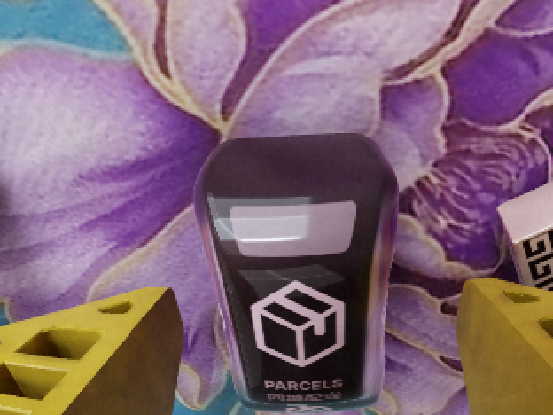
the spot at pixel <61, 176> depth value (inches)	4
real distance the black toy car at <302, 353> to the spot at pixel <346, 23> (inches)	2
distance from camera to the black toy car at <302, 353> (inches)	3
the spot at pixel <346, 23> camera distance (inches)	3
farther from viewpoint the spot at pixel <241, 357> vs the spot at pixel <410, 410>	spot at pixel <410, 410>
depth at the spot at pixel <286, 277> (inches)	3
